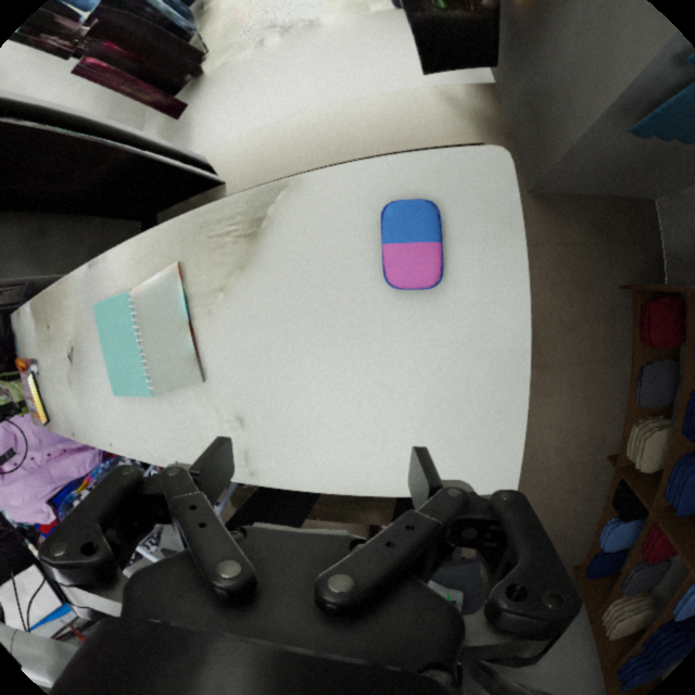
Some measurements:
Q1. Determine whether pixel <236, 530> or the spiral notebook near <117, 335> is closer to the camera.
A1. Pixel <236, 530>

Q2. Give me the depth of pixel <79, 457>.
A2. About 98 centimetres

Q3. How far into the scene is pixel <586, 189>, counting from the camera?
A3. About 111 centimetres

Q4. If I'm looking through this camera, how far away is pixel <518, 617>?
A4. About 4 centimetres

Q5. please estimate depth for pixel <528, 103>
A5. About 90 centimetres

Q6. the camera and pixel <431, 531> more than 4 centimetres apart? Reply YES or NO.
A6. YES

